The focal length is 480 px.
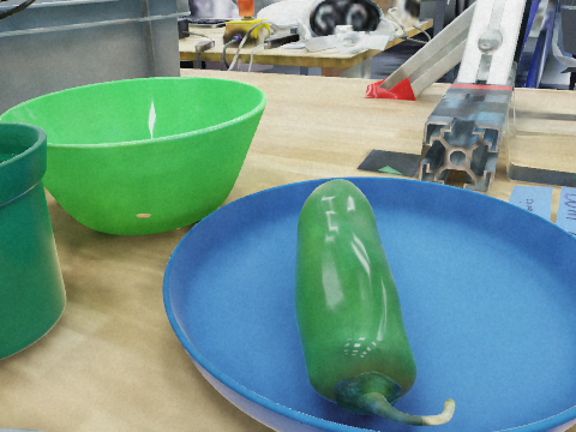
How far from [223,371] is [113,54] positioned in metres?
0.394

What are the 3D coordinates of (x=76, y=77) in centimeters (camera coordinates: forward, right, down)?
(45.1, -20.4, -13.4)

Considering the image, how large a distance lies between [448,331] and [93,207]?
0.184 metres

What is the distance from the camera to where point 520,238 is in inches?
9.79

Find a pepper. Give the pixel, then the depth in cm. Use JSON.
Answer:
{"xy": [335, 298], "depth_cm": 16.1}

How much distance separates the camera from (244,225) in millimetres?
270

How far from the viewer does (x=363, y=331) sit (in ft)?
0.476

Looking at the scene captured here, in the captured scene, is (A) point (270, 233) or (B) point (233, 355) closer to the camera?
(B) point (233, 355)

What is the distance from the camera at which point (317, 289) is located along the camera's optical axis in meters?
0.168

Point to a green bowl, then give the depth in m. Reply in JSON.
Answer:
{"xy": [124, 168], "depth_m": 0.227}

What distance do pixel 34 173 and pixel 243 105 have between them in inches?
6.82

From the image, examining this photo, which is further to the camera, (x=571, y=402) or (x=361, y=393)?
(x=571, y=402)

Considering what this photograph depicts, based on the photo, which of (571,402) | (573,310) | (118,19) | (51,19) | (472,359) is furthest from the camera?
(118,19)

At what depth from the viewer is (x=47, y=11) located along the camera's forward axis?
0.413m

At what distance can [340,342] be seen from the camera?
5.70 inches

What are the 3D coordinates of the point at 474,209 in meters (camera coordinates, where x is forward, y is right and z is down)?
(0.268, 0.102, -0.004)

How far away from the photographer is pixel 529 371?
17.8 cm

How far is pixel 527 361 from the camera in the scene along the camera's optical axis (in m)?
0.182

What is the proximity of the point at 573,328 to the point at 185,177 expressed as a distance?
7.27 inches
